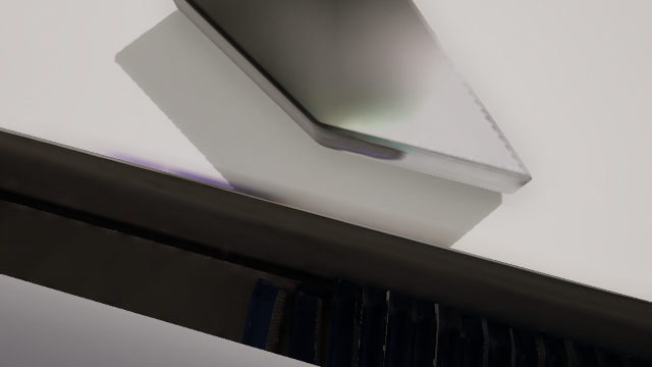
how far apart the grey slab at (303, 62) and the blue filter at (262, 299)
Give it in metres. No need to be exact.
0.35
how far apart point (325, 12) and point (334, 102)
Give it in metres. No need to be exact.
0.03
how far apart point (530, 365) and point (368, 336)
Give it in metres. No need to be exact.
0.13
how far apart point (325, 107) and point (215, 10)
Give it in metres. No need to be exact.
0.05
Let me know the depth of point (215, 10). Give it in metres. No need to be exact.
0.19
